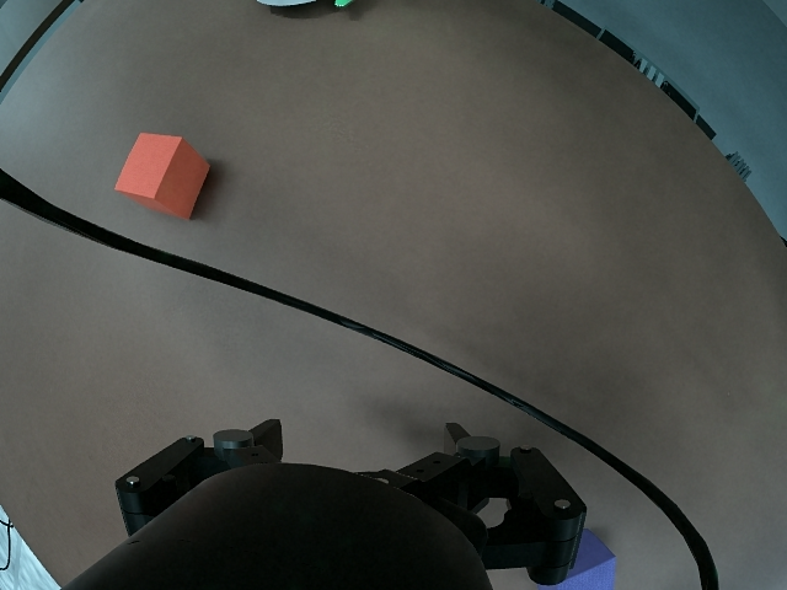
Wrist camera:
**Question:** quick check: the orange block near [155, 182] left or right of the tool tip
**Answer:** left

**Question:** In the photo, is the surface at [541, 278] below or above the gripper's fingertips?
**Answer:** above

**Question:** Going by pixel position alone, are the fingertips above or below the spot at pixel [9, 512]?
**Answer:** above

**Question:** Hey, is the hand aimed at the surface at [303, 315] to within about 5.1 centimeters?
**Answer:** no

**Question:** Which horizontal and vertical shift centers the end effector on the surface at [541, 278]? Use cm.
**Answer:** 14.8 centimeters to the right, then 10.2 centimeters up

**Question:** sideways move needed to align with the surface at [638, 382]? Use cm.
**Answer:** 25.9 centimeters to the right

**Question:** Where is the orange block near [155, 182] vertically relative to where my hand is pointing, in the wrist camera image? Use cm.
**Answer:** 17.9 centimeters up

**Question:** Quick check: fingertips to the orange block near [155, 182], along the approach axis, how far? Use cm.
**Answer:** 4.1 centimeters

